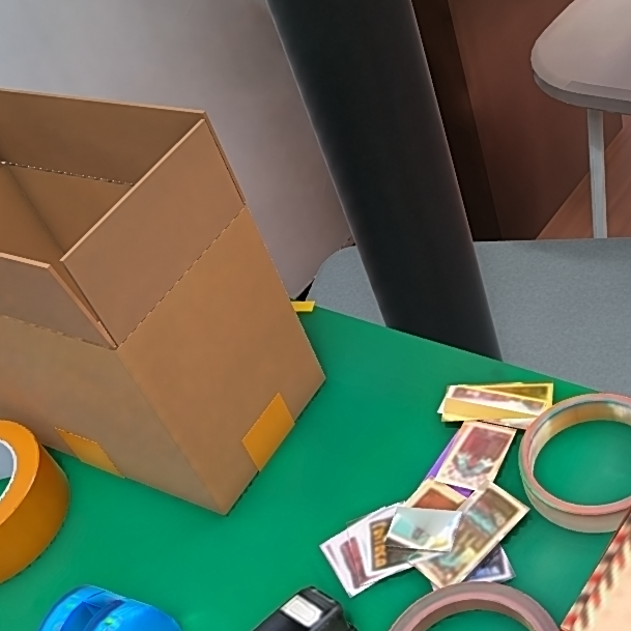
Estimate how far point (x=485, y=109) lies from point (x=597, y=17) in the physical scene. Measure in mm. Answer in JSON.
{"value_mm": 235}
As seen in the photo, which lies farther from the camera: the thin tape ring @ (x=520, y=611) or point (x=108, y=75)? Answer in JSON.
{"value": "point (x=108, y=75)"}
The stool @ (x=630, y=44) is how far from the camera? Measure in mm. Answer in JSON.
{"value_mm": 1357}
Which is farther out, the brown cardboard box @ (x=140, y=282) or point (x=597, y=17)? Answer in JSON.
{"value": "point (x=597, y=17)"}
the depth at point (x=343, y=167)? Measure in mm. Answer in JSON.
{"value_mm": 1001}
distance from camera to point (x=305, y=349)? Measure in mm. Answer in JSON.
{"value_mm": 646}
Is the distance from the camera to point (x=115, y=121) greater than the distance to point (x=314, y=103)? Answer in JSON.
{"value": false}
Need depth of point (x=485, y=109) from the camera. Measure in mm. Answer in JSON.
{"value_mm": 1597}
